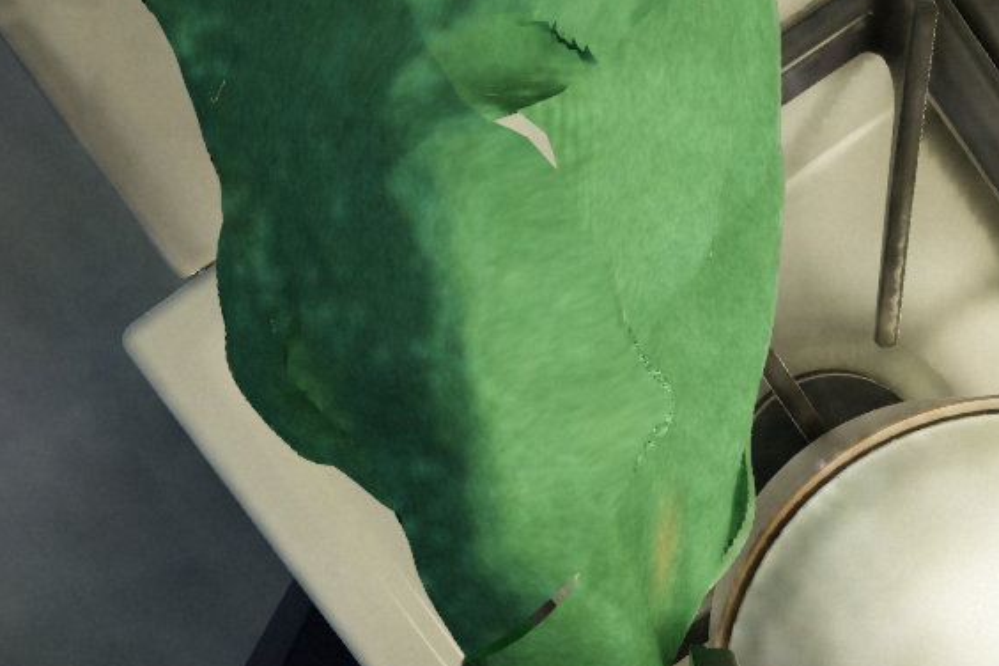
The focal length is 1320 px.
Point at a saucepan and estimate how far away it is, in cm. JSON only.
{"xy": [794, 477], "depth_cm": 37.2}
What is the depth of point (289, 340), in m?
0.184
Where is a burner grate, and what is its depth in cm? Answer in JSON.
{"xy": [939, 69], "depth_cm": 42.1}
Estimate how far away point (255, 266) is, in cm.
19.6
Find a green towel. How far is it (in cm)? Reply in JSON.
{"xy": [511, 326], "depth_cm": 15.5}
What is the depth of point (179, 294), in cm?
41.8
